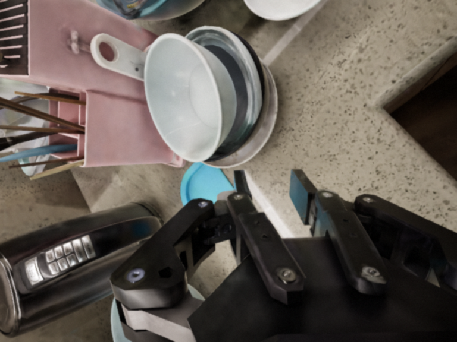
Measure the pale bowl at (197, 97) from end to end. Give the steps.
Actual size ≈ 13.9 cm
Opposite edges: (168, 33), (212, 154)
Size in pixels = sqrt((212 - 168)^2 + (154 - 33)^2) = 129 px
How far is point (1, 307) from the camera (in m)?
0.307
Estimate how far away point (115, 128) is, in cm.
33.6
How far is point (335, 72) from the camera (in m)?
0.310
